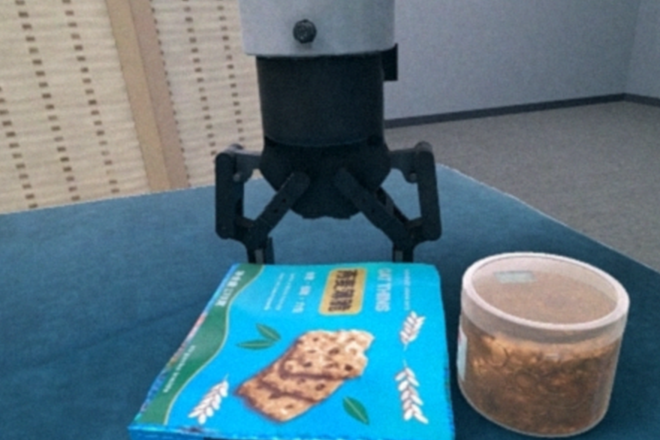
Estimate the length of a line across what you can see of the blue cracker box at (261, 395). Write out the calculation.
Actual size: about 13.5 cm
Endpoints: (148, 395), (450, 395)
Size in the image = 450 - 148 = 302 px
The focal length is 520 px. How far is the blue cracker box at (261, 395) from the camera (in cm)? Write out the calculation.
Distance from the camera = focal length * actual size / size in the image = 520 * 13.5 / 302 = 23.2 cm
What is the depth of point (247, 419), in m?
0.22
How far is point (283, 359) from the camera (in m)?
0.26
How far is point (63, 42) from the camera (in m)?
0.79
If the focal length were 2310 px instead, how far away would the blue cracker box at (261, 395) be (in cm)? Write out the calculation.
Distance from the camera = focal length * actual size / size in the image = 2310 * 13.5 / 302 = 103.3 cm
